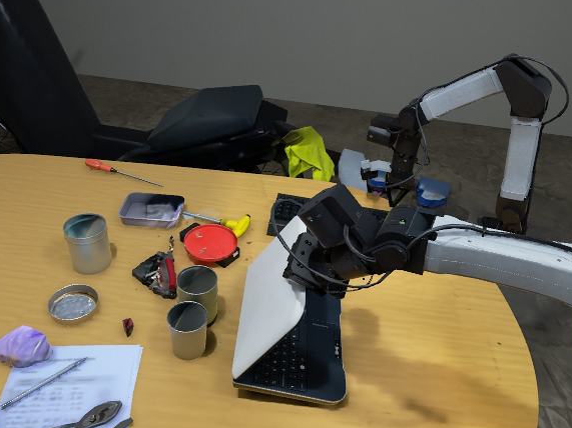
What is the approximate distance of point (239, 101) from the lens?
6.276 ft

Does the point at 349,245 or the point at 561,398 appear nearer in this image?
the point at 349,245

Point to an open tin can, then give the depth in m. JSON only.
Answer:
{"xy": [184, 340], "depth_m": 0.845}

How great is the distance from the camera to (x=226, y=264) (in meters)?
1.080

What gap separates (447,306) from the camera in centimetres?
105.7

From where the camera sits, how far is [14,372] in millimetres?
830

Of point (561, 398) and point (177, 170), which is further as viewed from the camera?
point (561, 398)

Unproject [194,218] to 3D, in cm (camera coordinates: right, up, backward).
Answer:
(-22.7, -1.1, -121.1)

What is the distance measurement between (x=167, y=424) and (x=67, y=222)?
0.467m

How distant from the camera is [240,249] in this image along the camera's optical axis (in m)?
1.137

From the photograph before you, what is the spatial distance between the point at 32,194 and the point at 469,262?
108.0 centimetres

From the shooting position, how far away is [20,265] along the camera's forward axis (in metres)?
1.030

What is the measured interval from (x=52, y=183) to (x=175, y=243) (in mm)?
408

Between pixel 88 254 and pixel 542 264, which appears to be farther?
pixel 88 254

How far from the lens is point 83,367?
851 mm

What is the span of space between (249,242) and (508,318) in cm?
59.0

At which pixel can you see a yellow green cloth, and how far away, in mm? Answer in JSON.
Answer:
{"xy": [304, 154], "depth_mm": 1922}

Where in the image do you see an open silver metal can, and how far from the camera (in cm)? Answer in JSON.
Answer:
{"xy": [89, 238], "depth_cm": 97.0}

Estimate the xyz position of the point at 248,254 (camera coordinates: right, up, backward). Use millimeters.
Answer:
(-86, -94, -1126)

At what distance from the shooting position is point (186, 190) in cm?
130.1

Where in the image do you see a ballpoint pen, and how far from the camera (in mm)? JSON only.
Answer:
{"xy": [27, 391], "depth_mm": 797}

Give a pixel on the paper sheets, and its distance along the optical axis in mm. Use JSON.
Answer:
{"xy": [63, 397], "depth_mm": 804}
